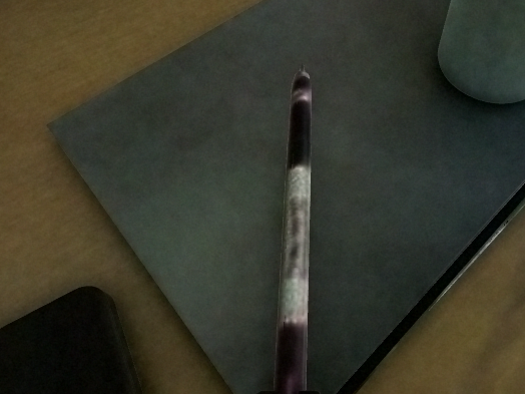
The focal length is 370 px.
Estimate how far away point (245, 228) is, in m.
0.20
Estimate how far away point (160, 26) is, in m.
0.30
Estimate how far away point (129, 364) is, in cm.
17.5
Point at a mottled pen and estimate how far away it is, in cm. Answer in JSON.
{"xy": [285, 384], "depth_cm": 11.5}
